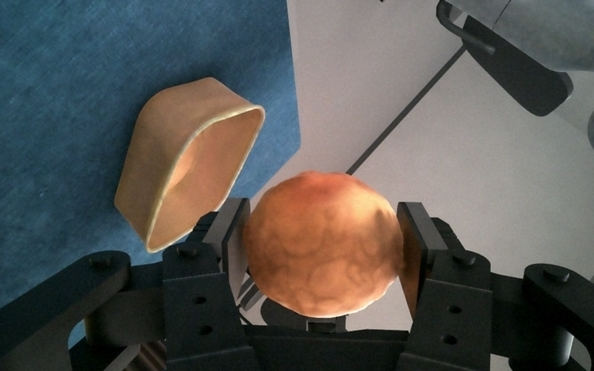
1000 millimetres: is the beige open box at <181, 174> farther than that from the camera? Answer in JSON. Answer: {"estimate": false}
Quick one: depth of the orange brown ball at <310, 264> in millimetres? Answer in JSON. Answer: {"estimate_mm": 126}
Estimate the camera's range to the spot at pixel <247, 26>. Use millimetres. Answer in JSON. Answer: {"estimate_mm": 428}
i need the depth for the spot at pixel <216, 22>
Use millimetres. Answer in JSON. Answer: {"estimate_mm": 387}
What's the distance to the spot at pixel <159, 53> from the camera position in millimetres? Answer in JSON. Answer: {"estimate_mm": 357}
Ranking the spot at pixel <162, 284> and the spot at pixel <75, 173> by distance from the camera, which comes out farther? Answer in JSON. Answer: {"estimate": "spot at pixel <75, 173>"}
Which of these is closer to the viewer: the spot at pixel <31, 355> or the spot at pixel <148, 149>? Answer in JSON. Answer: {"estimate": "spot at pixel <31, 355>"}
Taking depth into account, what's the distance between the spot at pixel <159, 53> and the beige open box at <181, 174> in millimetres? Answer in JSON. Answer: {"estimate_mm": 186}
